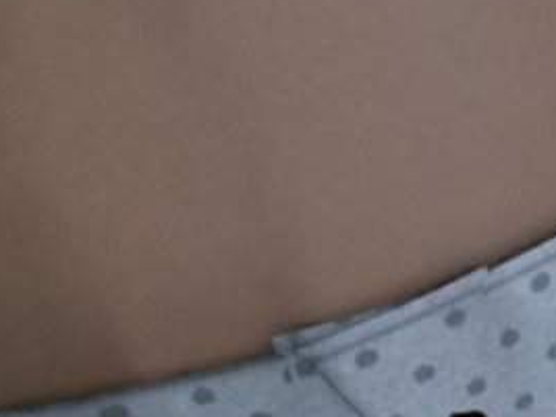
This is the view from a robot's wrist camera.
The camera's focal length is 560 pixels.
the point at (46,75) depth: 0.18 m
the point at (532,359) range from camera: 0.21 m
lens-to-point at (436,374) distance: 0.21 m
estimated depth of the point at (407,388): 0.21 m
the point at (17,249) observed depth: 0.19 m
